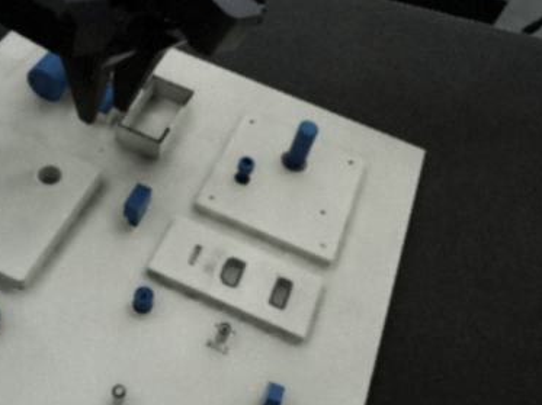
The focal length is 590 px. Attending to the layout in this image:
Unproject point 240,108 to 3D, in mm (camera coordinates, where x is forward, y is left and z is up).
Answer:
(522, 28, 84)

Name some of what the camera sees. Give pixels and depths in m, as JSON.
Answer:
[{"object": "blue cylinder", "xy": [301, 135], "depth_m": 0.455}]

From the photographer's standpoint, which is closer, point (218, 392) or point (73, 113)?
point (218, 392)

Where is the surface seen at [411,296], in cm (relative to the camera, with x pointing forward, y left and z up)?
(45.8, -10.4, -7.0)

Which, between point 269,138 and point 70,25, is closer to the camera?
point 70,25

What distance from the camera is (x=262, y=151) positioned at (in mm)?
487

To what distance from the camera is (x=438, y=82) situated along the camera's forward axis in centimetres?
61.6

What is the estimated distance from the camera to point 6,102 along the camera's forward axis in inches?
18.36

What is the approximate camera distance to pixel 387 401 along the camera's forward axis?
407 mm

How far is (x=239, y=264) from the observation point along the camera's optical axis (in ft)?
1.394

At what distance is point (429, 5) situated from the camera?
2.469 ft

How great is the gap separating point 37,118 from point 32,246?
128 mm

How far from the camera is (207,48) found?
1.141ft

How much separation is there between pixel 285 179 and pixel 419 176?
12.5cm

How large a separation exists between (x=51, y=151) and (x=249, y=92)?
18.9 cm

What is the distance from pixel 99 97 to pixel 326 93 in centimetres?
24.7

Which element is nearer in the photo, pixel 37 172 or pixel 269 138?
pixel 37 172

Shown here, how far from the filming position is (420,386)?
0.418 metres
